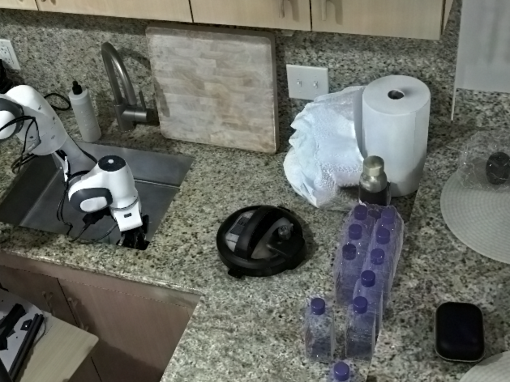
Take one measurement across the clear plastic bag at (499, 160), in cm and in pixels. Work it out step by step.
True size ≈ 14.6 cm
Edge pixels: (496, 190), (503, 129)
Apparent size = √((503 - 496)² + (190 - 129)²) = 61 px
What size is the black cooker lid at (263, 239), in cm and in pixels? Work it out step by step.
True size ≈ 22.7 cm
Edge pixels: (217, 253), (302, 229)
Apparent size = √((302 - 217)² + (253 - 229)²) = 88 px
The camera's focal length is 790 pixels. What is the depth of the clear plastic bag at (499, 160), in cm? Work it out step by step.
Depth = focal length · true size / apparent size = 790 · 14.6 / 61 = 189.1 cm
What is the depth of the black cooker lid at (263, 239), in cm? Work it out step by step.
Depth = focal length · true size / apparent size = 790 · 22.7 / 88 = 203.8 cm
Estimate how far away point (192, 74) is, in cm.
223.1
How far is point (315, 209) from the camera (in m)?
2.114
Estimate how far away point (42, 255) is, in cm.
217.0
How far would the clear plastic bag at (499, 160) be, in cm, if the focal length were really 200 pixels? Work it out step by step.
Depth = focal length · true size / apparent size = 200 · 14.6 / 61 = 47.9 cm
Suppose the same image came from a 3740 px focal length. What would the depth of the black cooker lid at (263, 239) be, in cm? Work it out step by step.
Depth = focal length · true size / apparent size = 3740 · 22.7 / 88 = 964.8 cm
